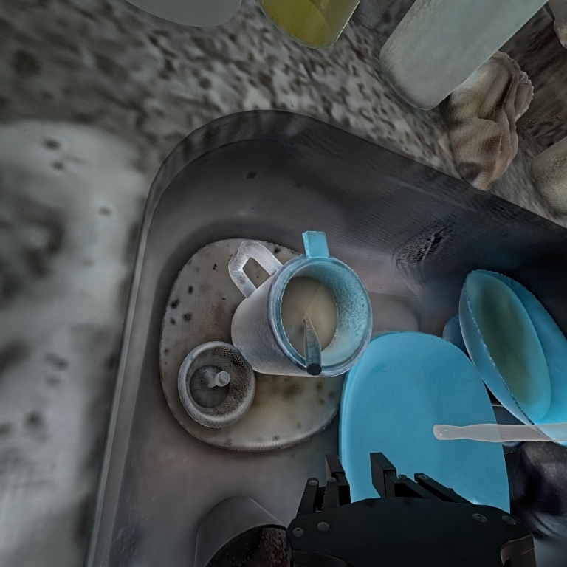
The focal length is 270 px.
Query: How far away does the drain strainer at <218, 382> sit from the point where this was shot? Report lengths in cm.
Result: 20.1 centimetres.
Query: How far off is pixel <381, 471> from whoever took this picture? Report lengths in cm.
Result: 14.9 centimetres.
Query: distance from camera to the mug at <256, 336>? Report lengths in cm.
Result: 18.5 centimetres.
Query: I wonder if pixel <210, 554> is further away from the camera than pixel <398, 184>. (Y/N)
Result: N.
Query: Tell me how far into the scene pixel <277, 431> sits, measured from the camera. Report lengths in cm.
Result: 23.2 centimetres.
Query: is the spoon at <315, 362> more distant from the lens than pixel <326, 411>
(Y/N)
Result: N.
Query: How far away from the viewer does pixel <229, 300> sit? Report lengths in cm.
Result: 25.4 centimetres.
